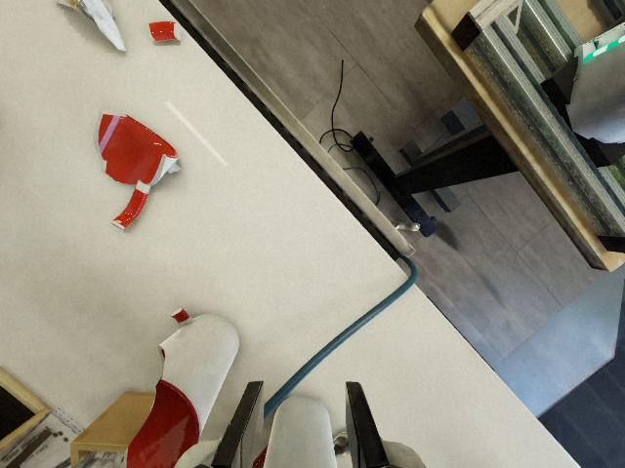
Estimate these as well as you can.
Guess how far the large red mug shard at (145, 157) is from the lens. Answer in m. About 0.234 meters.
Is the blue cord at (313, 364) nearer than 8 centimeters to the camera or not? Nope.
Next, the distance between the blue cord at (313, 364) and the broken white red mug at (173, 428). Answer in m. About 0.145 meters.
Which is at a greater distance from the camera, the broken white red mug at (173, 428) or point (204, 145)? Point (204, 145).
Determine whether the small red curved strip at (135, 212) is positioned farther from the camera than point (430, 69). Nope.
